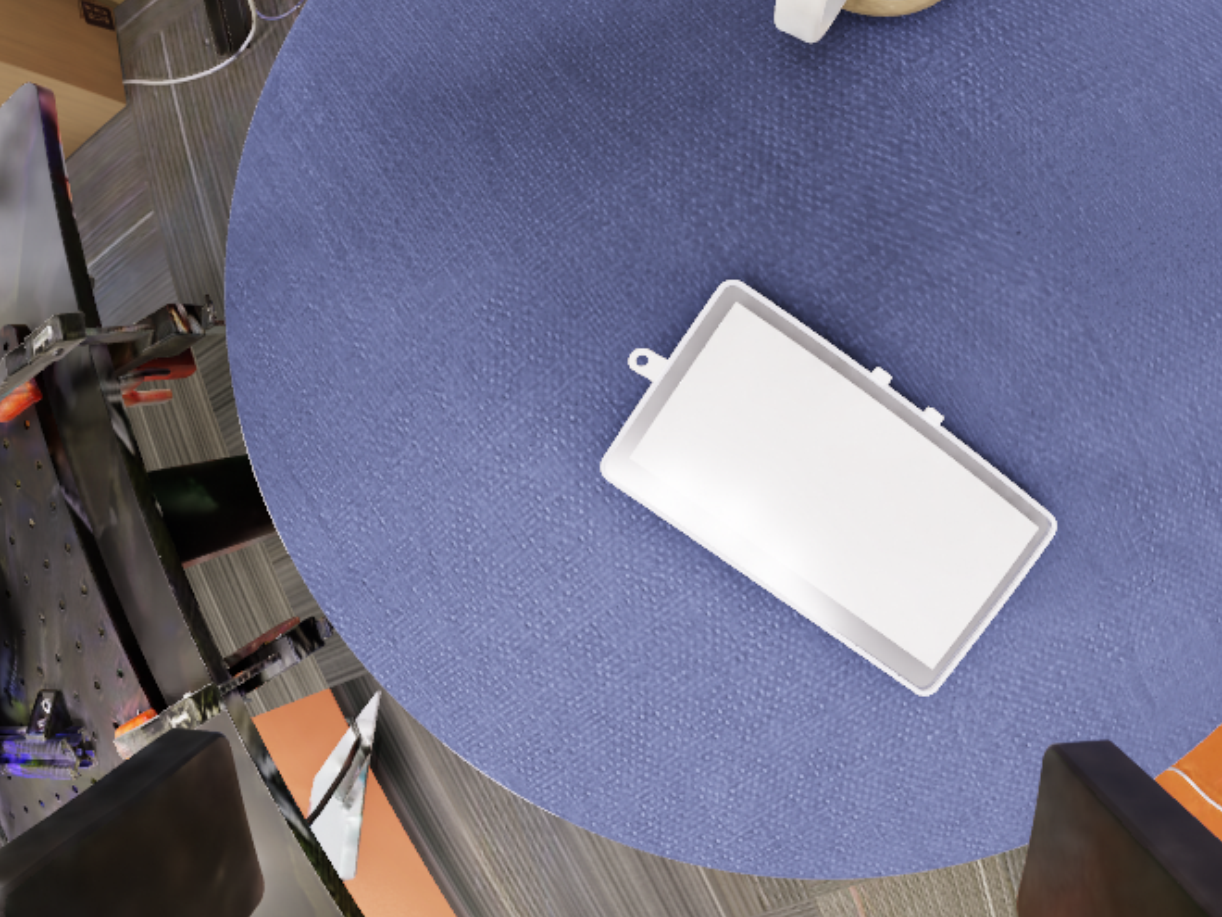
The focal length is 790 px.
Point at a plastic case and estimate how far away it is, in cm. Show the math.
Location: (735, 443)
Endpoints: (751, 577), (890, 375)
Size in the image = √((890 - 751)² + (577 - 375)²) = 245 px
Actual size ≈ 9.8 cm
Distance from the camera = focal length × actual size / size in the image = 790 × 9.8 / 245 = 31.6 cm
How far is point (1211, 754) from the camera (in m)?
1.120
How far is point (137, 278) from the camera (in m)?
1.042
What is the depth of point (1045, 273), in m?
0.304
